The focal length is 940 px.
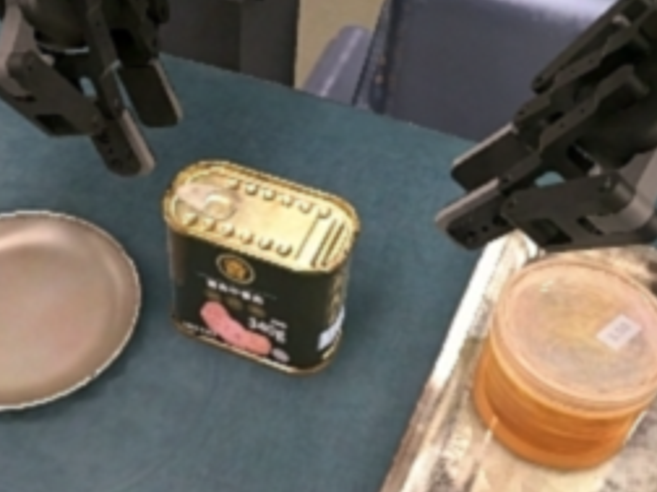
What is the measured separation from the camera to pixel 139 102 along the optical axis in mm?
469

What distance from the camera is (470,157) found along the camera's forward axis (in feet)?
1.38

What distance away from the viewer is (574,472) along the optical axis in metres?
0.49

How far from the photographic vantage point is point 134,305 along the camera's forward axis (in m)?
0.52

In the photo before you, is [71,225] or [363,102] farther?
[363,102]

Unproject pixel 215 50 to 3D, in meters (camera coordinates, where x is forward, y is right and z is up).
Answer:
(0.792, -0.096, 0.166)

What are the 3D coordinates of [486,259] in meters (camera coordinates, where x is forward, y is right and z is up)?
(0.562, 0.091, -0.007)

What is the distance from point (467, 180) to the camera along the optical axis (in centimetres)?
43.0

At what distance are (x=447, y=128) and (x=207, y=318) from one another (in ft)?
1.32

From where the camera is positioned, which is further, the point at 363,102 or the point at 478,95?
the point at 363,102

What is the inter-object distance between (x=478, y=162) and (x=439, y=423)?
0.15 m

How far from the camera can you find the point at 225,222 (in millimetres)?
470

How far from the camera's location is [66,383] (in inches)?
19.51

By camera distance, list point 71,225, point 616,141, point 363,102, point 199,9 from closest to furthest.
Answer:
point 616,141 < point 71,225 < point 199,9 < point 363,102

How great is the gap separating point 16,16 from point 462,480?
0.31 m

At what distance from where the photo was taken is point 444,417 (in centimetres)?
49.7

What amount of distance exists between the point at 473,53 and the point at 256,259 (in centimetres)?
39.6
